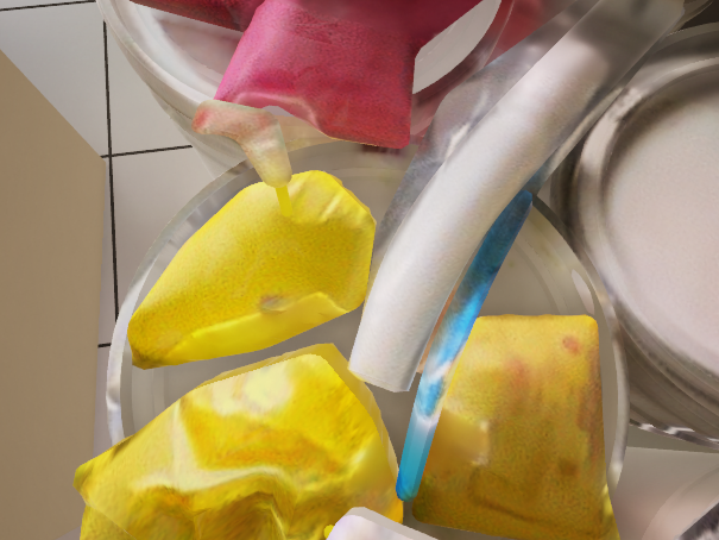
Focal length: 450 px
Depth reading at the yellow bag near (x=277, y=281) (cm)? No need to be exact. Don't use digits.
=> twenty-six centimetres
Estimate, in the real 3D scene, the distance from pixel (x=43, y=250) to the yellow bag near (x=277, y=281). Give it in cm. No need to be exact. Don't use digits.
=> forty-two centimetres
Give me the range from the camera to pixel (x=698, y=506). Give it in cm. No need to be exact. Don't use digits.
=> thirty-six centimetres
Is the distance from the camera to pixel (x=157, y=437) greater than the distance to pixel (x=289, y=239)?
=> no
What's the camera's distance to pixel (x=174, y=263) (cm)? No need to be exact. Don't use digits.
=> twenty-seven centimetres
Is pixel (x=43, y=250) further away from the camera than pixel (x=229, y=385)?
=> yes
